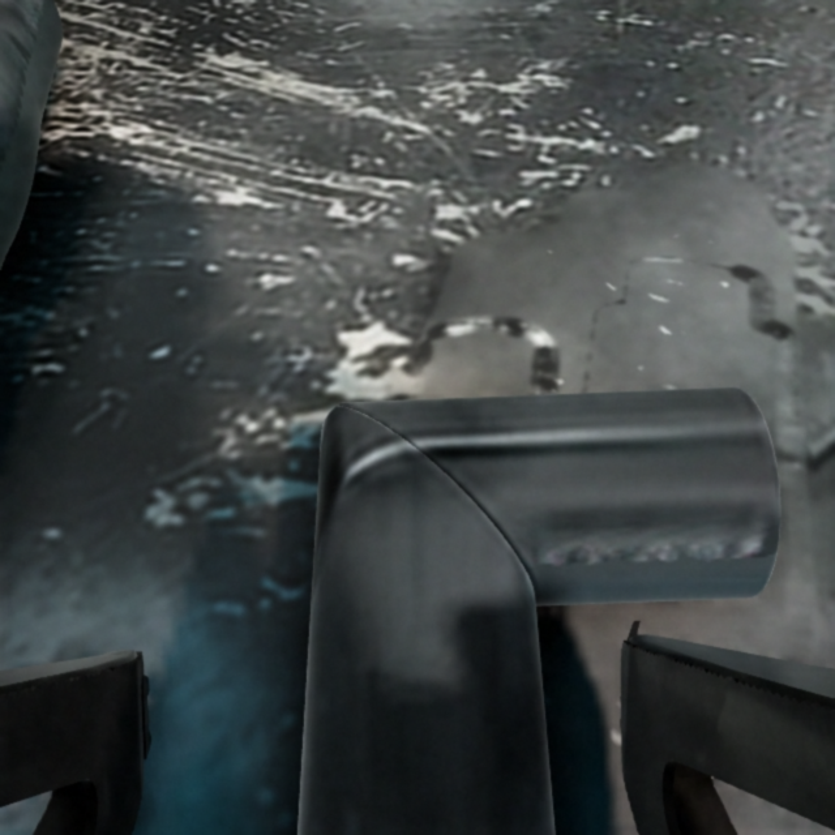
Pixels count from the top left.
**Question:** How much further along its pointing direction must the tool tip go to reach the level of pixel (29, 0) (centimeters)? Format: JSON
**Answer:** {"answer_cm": 8.5}

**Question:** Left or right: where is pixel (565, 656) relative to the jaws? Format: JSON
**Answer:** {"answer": "right"}

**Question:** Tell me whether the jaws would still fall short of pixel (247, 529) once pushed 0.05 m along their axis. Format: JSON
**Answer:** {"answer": false}

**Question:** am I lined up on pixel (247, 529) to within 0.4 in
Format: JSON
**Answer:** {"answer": false}

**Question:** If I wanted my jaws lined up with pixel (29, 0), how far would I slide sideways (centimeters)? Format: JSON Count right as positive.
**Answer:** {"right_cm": -7.0}

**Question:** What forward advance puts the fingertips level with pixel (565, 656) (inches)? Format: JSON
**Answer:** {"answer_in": 0.6}

